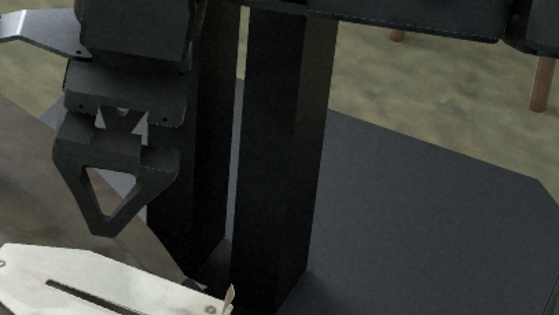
please estimate depth for the point at x=113, y=43
A) 63.1 cm
B) 109.6 cm
C) 36.3 cm
D) 190.5 cm
A
Estimate the camera's range to the point at x=192, y=32.
A) 140.0 cm
B) 30.1 cm
C) 301.6 cm
D) 65.0 cm
D
Answer this for the image: the point at x=389, y=233 closer to the camera than the point at x=242, y=160?
A) No
B) Yes
A
how far the point at x=113, y=43 from the point at x=525, y=50
A) 127.0 cm
B) 37.9 cm
C) 20.7 cm
D) 69.4 cm
C
Tell me the distance from the viewpoint to the point at x=525, y=50.
A) 59.0 cm
B) 28.7 cm
A
Estimate depth: the point at x=261, y=105.
A) 70.4 cm
B) 105.4 cm
C) 157.7 cm
D) 235.9 cm
B
Camera distance of the point at x=328, y=242?
A) 60.5 cm
B) 128.9 cm
C) 13.3 cm
D) 28.4 cm
B
